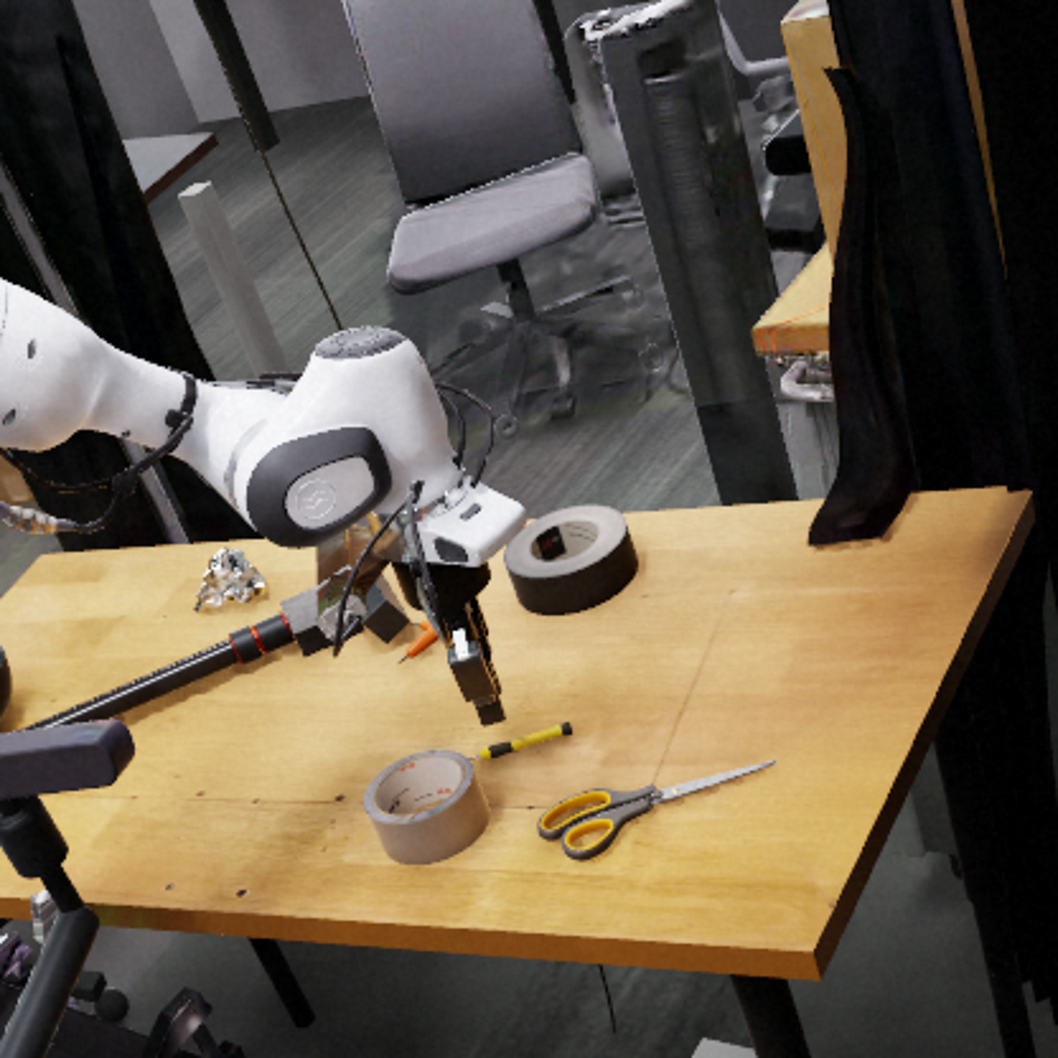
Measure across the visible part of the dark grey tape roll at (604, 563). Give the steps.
True size ≈ 12.4 cm
Edge pixels: (511, 580), (633, 540)
Apparent size = √((633 − 511)² + (580 − 540)²) = 128 px
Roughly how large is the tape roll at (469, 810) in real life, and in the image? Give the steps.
True size ≈ 9.6 cm
Edge pixels: (376, 831), (480, 783)
Apparent size = √((480 − 376)² + (831 − 783)²) = 115 px
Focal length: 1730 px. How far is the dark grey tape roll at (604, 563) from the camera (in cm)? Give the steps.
Distance = focal length × true size / apparent size = 1730 × 12.4 / 128 = 167.6 cm
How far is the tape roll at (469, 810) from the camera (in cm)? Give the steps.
Distance = focal length × true size / apparent size = 1730 × 9.6 / 115 = 144.4 cm
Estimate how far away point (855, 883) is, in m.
1.287
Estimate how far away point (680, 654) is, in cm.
156.4
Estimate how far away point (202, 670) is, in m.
1.784
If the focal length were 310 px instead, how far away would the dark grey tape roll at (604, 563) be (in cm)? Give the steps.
Distance = focal length × true size / apparent size = 310 × 12.4 / 128 = 30.0 cm
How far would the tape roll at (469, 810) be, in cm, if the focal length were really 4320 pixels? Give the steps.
Distance = focal length × true size / apparent size = 4320 × 9.6 / 115 = 360.6 cm
